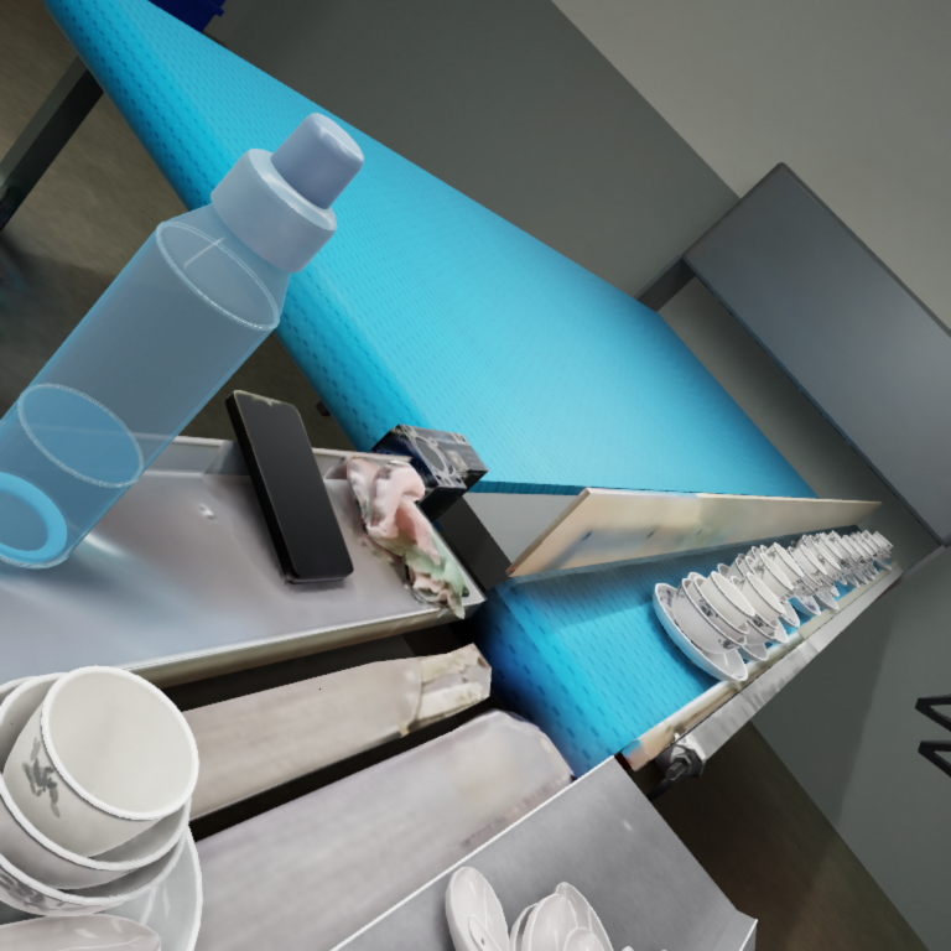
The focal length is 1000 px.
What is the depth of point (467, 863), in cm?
61.1
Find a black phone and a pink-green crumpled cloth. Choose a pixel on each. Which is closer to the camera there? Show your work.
Black phone: at (279, 422), depth ≈ 76.5 cm
Pink-green crumpled cloth: at (446, 578), depth ≈ 84.6 cm
Compare the depths: 76.5 < 84.6
Closer: black phone
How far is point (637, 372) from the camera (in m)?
2.734
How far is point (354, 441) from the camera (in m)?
1.245
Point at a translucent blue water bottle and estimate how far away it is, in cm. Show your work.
Pixel: (202, 311)
Opposite edges: (87, 313), (198, 412)
Span in the image = √((198 - 87)² + (412 - 313)²) = 149 px
Real span ≈ 6.8 cm
Distance = focal length · real span / span in the image = 1000 · 6.8 / 149 = 45.6 cm
